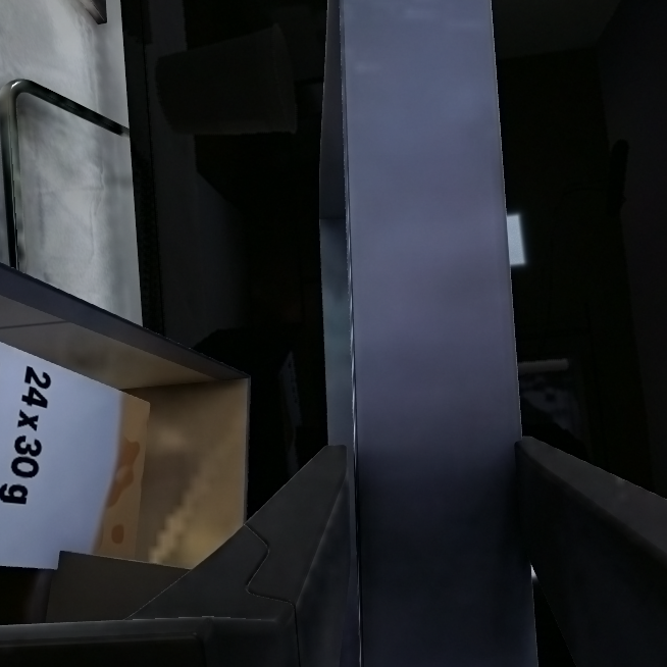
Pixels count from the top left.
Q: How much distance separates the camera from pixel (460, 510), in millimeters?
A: ~99 millimetres.
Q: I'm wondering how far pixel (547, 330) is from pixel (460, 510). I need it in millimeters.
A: ~337 millimetres.
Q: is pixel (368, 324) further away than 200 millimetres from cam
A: No.
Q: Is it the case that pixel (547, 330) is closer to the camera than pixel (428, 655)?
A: No.
